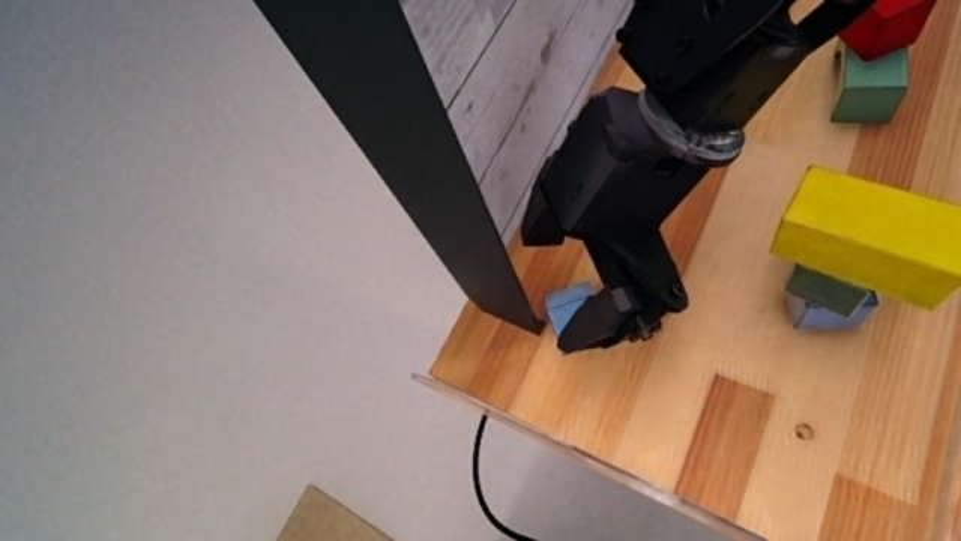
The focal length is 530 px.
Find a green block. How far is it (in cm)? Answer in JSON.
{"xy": [846, 299], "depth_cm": 22.4}
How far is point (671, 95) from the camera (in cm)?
17.0
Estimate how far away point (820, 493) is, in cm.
23.4
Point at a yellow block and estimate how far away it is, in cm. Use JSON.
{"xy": [927, 236], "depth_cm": 18.6}
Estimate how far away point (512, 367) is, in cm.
30.2
